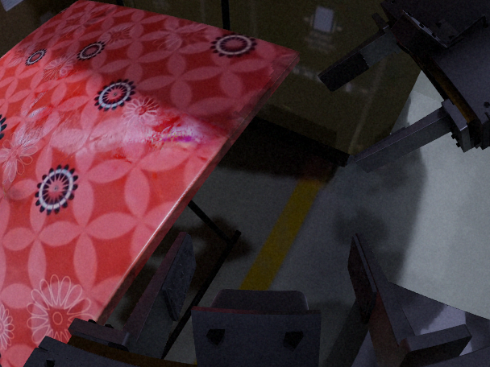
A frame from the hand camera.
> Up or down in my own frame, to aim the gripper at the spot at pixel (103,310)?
Down.
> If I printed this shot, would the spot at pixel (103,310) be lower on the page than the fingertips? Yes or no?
Yes.
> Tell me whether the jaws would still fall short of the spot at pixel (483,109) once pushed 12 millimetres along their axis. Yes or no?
Yes.
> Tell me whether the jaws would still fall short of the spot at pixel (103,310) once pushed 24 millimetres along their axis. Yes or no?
No.
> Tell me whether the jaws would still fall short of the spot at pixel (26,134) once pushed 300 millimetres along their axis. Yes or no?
No.
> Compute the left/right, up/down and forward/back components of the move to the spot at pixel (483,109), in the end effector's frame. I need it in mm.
132 millimetres right, 79 millimetres up, 22 millimetres forward.
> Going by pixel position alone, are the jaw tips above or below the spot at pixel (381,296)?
Above.
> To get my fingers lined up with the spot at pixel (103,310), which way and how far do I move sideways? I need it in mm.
148 millimetres left.
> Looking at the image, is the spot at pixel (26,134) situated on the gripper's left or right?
Left.
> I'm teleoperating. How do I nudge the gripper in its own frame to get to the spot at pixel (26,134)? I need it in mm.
349 millimetres left, 29 millimetres up, 159 millimetres forward.
